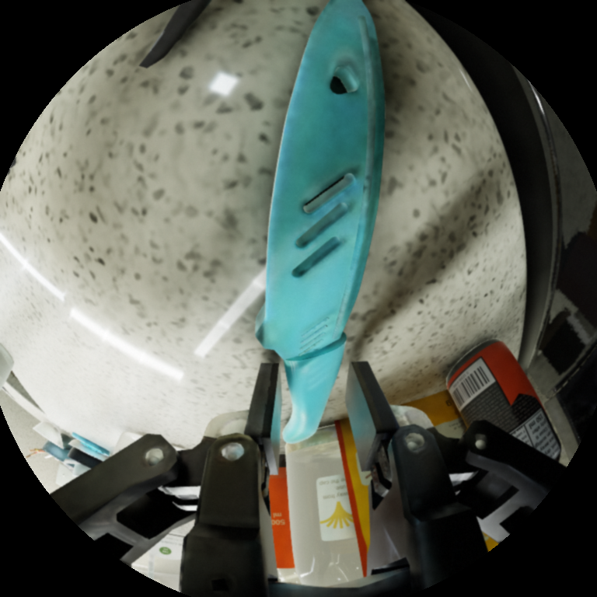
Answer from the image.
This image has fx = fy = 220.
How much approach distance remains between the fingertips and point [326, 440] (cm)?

2.5 centimeters

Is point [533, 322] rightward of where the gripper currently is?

yes

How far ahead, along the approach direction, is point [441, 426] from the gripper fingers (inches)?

0.5 inches

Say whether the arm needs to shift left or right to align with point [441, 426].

right

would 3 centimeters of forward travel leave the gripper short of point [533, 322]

no

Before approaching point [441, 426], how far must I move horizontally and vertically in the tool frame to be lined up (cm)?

right 9.5 centimeters, down 6.1 centimeters

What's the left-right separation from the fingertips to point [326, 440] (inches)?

right 0.5 inches

